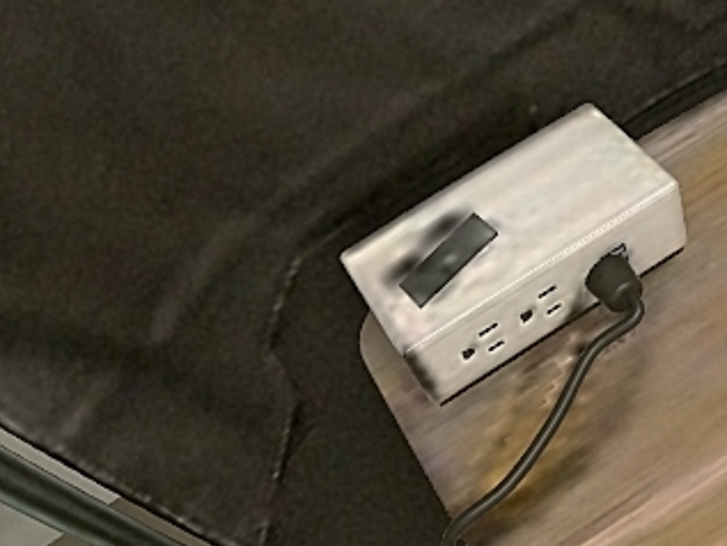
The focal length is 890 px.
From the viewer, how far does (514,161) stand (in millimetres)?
400

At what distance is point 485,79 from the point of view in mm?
420

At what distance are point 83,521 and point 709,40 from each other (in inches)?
16.27

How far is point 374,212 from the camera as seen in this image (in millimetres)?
440

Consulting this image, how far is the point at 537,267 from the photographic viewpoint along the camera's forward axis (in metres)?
0.359

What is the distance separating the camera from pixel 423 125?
1.380 feet

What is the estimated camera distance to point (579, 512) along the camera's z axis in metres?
0.341

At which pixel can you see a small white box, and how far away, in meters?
(565, 203), 0.373 meters

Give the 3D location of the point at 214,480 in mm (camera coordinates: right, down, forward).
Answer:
(-79, 107, 450)

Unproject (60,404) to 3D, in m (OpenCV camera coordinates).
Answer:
(-0.130, 0.054, 0.363)

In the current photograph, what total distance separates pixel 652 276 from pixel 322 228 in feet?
0.519

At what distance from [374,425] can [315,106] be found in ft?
0.711

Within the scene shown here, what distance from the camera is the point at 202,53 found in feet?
1.119

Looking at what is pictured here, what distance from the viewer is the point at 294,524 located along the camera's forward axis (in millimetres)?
510
